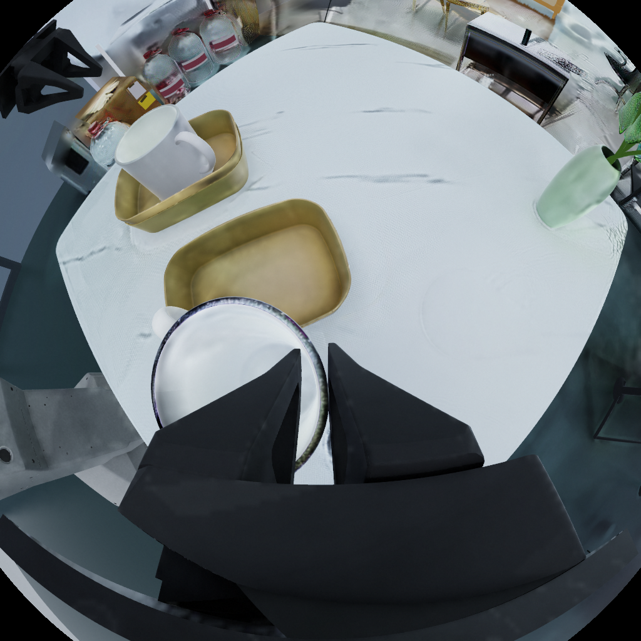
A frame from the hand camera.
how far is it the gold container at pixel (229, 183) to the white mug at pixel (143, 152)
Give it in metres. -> 0.127 metres
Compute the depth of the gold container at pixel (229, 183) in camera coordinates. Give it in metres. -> 0.263 metres
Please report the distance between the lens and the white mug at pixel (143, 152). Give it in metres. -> 0.242 metres
